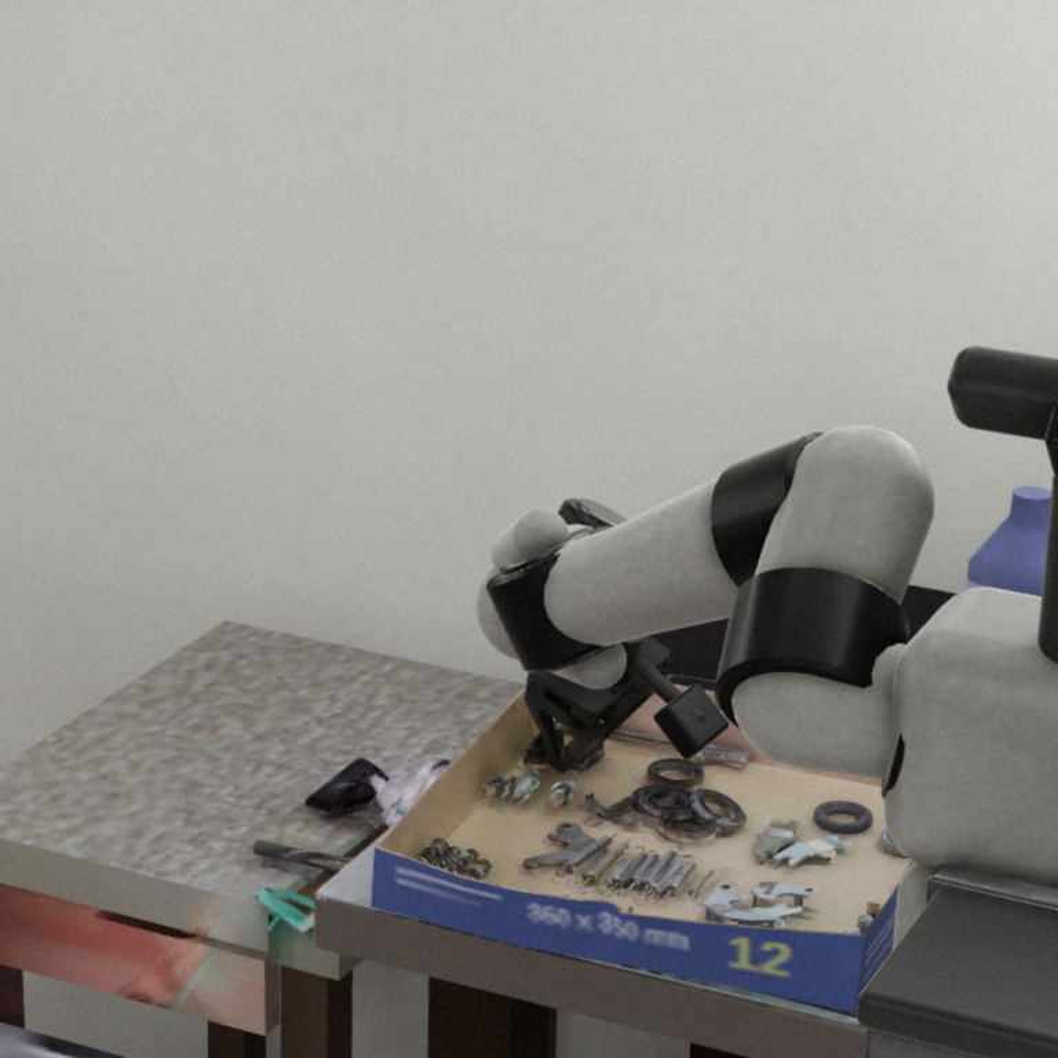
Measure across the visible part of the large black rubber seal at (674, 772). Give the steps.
Actual size: about 4.5 cm
Endpoints: (647, 768), (704, 777)
Size in the image = sqrt((704 - 647)^2 + (777 - 768)^2) = 58 px
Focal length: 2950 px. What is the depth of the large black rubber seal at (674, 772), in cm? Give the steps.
Distance from the camera = focal length * actual size / size in the image = 2950 * 4.5 / 58 = 228.9 cm
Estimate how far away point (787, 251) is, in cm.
267.8
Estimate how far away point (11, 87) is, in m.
2.984
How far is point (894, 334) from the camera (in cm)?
265.8
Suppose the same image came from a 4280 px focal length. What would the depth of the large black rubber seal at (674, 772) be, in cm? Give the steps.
Distance from the camera = focal length * actual size / size in the image = 4280 * 4.5 / 58 = 332.1 cm
